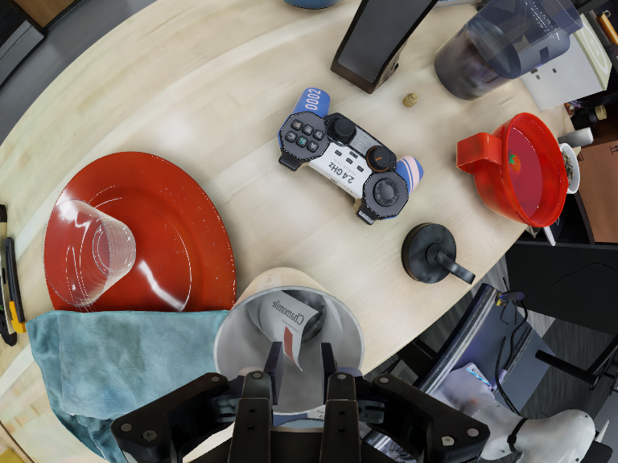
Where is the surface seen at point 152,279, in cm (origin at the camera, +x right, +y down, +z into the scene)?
(-16.7, 5.1, 24.9)

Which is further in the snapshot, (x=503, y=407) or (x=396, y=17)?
(x=503, y=407)

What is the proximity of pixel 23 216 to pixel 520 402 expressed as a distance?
1.335 metres

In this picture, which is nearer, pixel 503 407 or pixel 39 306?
pixel 39 306

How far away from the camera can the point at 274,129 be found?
0.871 ft

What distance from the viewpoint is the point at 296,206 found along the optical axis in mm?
271

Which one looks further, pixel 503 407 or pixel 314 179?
pixel 503 407

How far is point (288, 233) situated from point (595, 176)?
109.7 cm

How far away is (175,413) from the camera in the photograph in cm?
7.5

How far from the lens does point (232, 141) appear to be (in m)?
0.260

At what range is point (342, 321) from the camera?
0.199 meters

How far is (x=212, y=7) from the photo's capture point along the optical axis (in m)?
0.247

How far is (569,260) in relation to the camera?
85.9 centimetres

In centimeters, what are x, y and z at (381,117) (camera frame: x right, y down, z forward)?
(8.3, -13.1, 28.0)

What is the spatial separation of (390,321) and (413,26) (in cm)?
30.3

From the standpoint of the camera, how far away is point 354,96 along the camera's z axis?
27.5cm

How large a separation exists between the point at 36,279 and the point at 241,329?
31.7 cm
